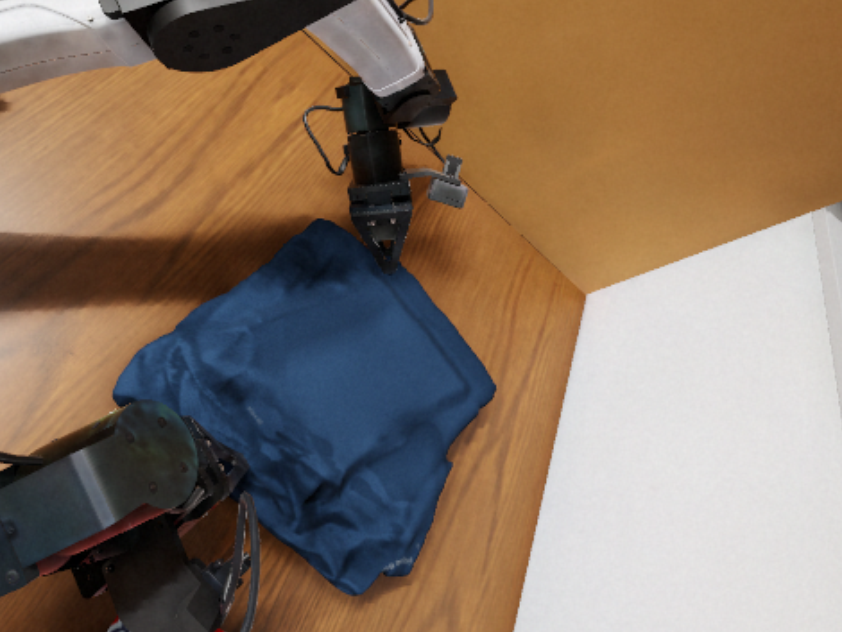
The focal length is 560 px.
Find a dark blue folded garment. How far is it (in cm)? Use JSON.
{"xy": [312, 434], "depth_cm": 49.3}
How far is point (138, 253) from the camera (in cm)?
53.2
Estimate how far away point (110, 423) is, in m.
0.272
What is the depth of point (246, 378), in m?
0.479
